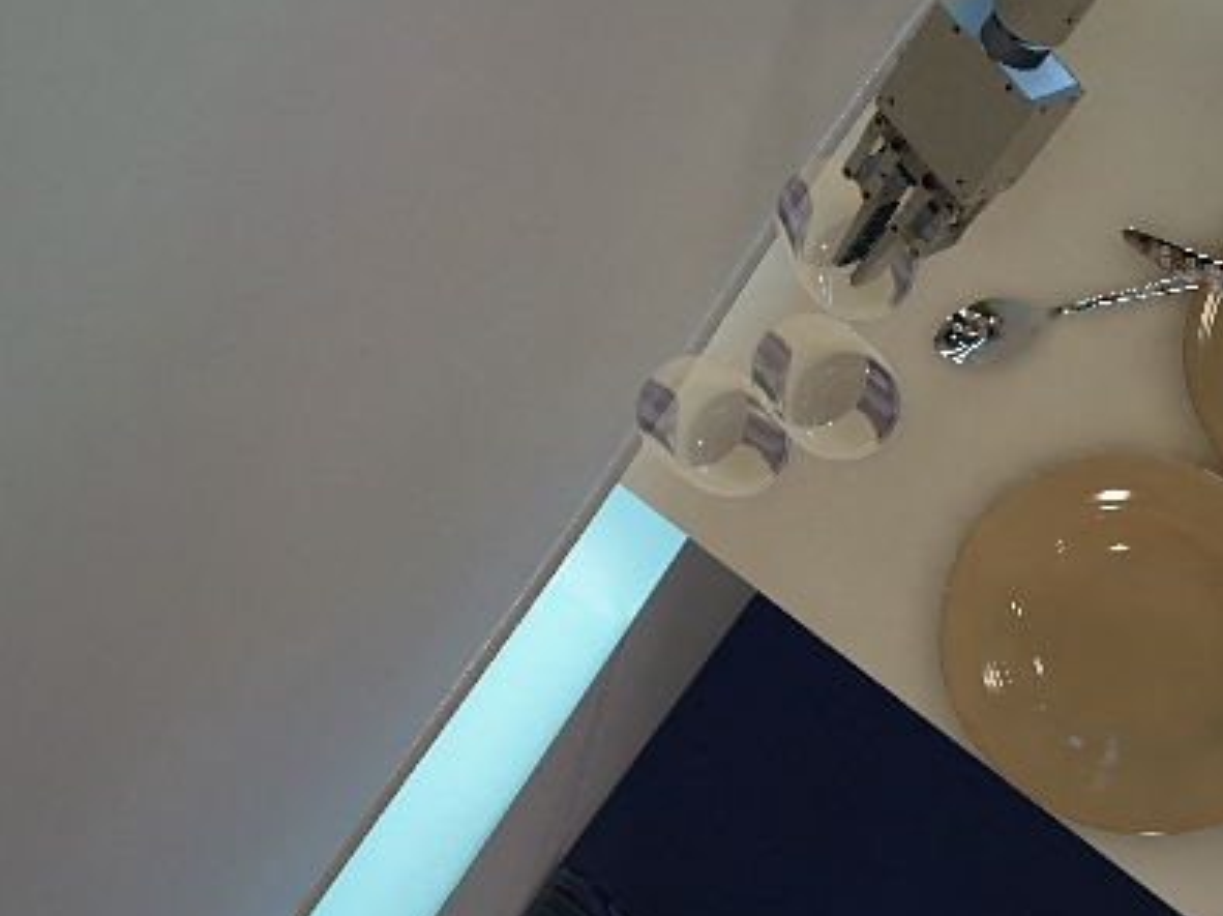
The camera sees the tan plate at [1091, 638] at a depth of 3.9 feet.
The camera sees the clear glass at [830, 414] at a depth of 4.2 feet.
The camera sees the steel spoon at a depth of 4.1 feet.
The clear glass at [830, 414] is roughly 0.2 feet across.
